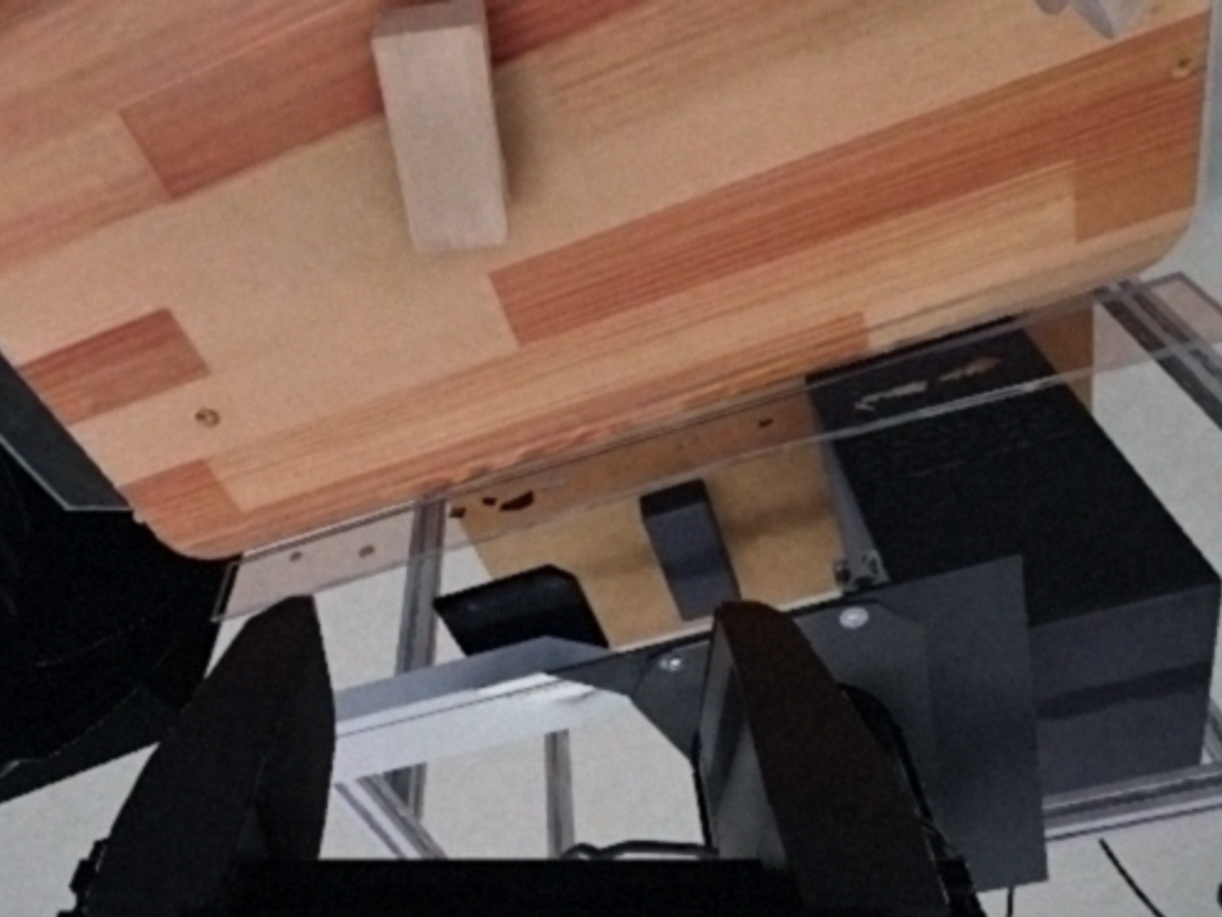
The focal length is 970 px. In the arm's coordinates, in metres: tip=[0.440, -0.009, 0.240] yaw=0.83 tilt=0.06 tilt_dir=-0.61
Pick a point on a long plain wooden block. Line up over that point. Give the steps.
Long plain wooden block: pixel (447, 188)
Spot straight below the gripper: (514, 137)
Offset right in the picture ≈ -0.019 m
Offset up in the picture ≈ -0.004 m
Picture right, in the arm's axes = (cos(yaw), sin(yaw)) = (cos(0.83), sin(0.83)) = (0.675, 0.738)
Picture up, in the arm's axes = (-sin(yaw), cos(yaw)) = (-0.738, 0.675)
Move = offset right * picture right + offset up * picture up = -0.019 * (0.675, 0.738) + (-0.004) * (-0.738, 0.675) = (-0.010, -0.017) m
Target = tip + move = (0.440, -0.009) + (-0.010, -0.017) = (0.430, -0.026) m
Length of the move = sqrt((-0.010)^2 + (-0.017)^2) = 0.01972 m
Lined up already (within 0.02 m)? 0.01972 < 0.02, so yes
